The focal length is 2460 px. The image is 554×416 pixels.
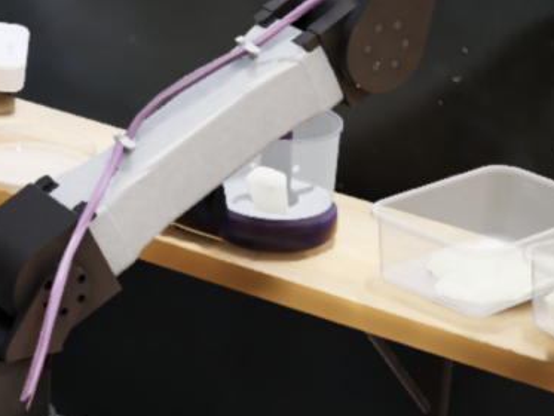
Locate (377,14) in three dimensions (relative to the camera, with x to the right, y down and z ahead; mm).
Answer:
(64, -123, 1567)

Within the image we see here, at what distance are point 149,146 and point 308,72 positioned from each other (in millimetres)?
114

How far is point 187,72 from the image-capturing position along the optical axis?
2152mm

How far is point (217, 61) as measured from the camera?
156.7cm

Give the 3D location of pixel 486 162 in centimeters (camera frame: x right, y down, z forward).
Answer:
(17.0, -3.7, 200.3)

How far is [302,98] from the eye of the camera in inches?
62.14

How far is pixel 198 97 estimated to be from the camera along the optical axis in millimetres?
1566

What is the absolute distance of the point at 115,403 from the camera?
228.5cm

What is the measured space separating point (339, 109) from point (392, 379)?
0.236 m

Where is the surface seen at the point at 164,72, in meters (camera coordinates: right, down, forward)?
(-0.099, -0.120, 2.166)

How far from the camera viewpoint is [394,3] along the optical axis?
1572 mm

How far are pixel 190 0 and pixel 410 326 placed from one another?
17.18 inches

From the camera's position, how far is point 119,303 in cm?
225.5

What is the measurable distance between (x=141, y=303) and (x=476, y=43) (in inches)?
17.34

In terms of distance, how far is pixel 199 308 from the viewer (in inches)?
86.75

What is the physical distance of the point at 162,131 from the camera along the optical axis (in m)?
1.551
